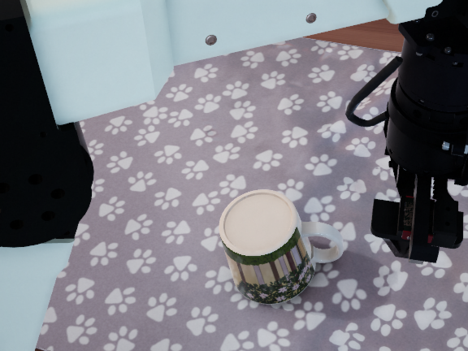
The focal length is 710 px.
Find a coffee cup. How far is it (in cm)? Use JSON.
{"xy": [280, 261], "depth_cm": 61.7}
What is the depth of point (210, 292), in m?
0.683
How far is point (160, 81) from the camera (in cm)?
30.9
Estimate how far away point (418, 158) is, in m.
0.456
